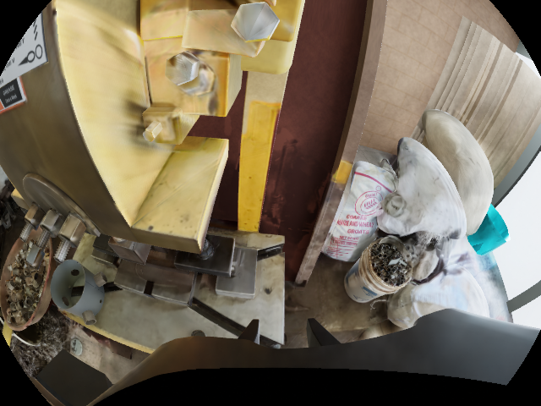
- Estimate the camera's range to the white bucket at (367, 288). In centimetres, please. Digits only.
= 91.6
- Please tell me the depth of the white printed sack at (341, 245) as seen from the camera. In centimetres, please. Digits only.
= 104.2
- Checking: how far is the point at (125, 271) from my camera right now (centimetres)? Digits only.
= 31.9
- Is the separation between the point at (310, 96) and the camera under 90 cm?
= Yes.
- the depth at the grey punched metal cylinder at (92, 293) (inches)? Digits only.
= 10.0
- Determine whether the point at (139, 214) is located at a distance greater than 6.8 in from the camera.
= No.
